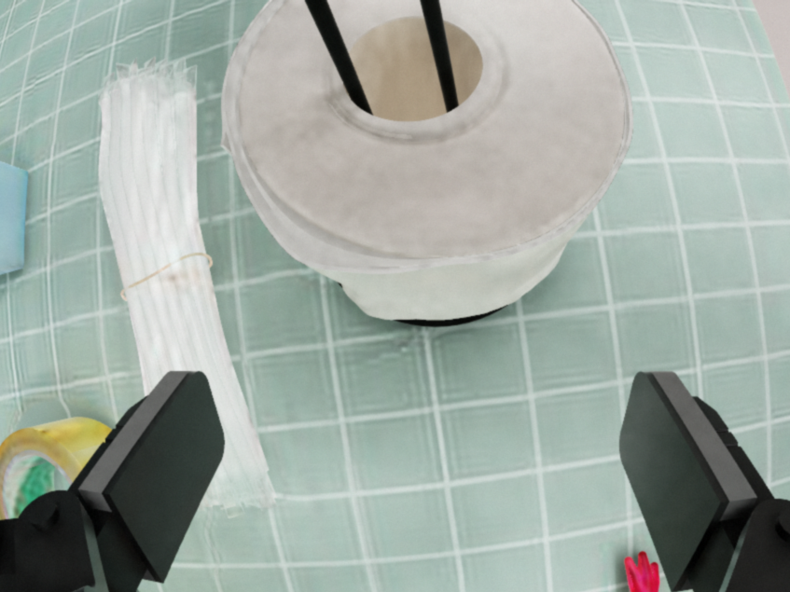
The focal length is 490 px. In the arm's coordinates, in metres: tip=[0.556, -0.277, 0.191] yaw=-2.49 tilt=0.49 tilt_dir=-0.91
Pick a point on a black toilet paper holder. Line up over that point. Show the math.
Black toilet paper holder: at (349, 75)
Spot straight below the gripper: (435, 362)
Error right in the picture ≈ -0.020 m
Error up in the picture ≈ 0.083 m
Picture right, in the arm's axes = (cos(yaw), sin(yaw)) = (cos(-2.49), sin(-2.49)) = (-0.795, -0.606)
Picture up, in the arm's axes = (-sin(yaw), cos(yaw)) = (0.606, -0.795)
Move = error right * picture right + error up * picture up = -0.020 * (-0.795, -0.606) + 0.083 * (0.606, -0.795) = (0.066, -0.054) m
Target = tip + move = (0.556, -0.277) + (0.066, -0.054) = (0.622, -0.331) m
Distance to move = sqrt(0.066^2 + (-0.054)^2) = 0.085 m
Lined up already (within 0.02 m)? 0.085 >= 0.02, so no
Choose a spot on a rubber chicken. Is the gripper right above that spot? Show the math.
Rubber chicken: at (641, 576)
Spot straight below the gripper: (435, 362)
Error right in the picture ≈ 0.109 m
Error up in the picture ≈ -0.114 m
Picture right, in the arm's axes = (cos(yaw), sin(yaw)) = (cos(-2.49), sin(-2.49)) = (-0.795, -0.606)
Picture up, in the arm's axes = (-sin(yaw), cos(yaw)) = (0.606, -0.795)
Move = error right * picture right + error up * picture up = 0.109 * (-0.795, -0.606) + (-0.114) * (0.606, -0.795) = (-0.156, 0.025) m
Target = tip + move = (0.556, -0.277) + (-0.156, 0.025) = (0.400, -0.252) m
Distance to move = sqrt((-0.156)^2 + 0.025^2) = 0.158 m
Lined up (within 0.02 m)? 0.158 >= 0.02, so no
